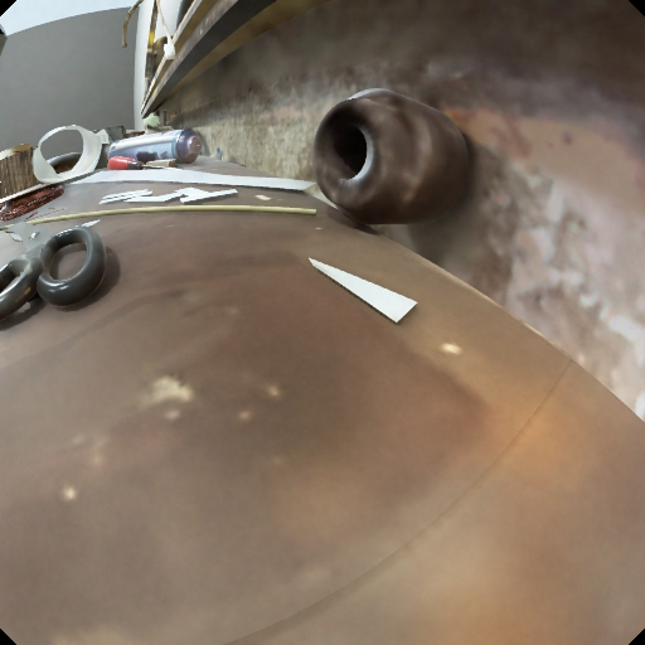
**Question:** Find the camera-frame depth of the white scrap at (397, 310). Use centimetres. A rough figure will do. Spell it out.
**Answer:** ten centimetres

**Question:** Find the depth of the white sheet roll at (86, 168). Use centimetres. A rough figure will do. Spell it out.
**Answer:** forty-seven centimetres

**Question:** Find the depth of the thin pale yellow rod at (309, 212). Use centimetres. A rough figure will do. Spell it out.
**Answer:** nineteen centimetres

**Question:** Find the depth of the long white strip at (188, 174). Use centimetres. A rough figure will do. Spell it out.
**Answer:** thirty-three centimetres

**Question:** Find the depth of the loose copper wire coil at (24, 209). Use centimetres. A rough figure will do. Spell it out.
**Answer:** twenty-three centimetres

